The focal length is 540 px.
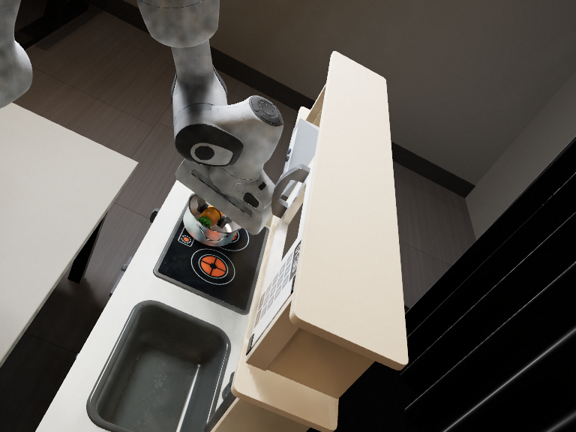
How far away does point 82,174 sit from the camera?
1.245m

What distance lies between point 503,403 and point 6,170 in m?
1.317

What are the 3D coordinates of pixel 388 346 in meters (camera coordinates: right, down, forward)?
(0.094, 0.123, 0.504)

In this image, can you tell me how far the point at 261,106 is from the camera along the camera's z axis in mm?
895

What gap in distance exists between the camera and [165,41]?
730 millimetres

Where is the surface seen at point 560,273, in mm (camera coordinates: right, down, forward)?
(740, 156, 1461)

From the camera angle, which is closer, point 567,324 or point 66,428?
point 66,428

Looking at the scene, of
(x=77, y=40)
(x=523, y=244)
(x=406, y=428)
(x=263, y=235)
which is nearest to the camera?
(x=263, y=235)

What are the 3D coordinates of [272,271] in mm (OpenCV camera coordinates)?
(-19, 69, 679)

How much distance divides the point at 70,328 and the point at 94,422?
780mm

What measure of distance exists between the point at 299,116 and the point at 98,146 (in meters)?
0.556

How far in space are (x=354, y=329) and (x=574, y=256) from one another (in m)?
1.170

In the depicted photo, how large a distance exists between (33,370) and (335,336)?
3.606 ft

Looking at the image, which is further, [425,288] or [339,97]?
[425,288]

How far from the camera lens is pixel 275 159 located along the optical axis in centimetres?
257.3

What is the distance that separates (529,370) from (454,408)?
36.1cm

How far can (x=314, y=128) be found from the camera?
0.981 metres

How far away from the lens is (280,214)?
2.552ft

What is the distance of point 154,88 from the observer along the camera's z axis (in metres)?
2.532

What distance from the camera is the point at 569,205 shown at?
1.509 meters

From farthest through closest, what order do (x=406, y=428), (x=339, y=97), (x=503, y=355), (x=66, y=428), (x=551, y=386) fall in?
(x=406, y=428) → (x=503, y=355) → (x=551, y=386) → (x=339, y=97) → (x=66, y=428)

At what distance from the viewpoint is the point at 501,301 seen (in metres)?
1.594
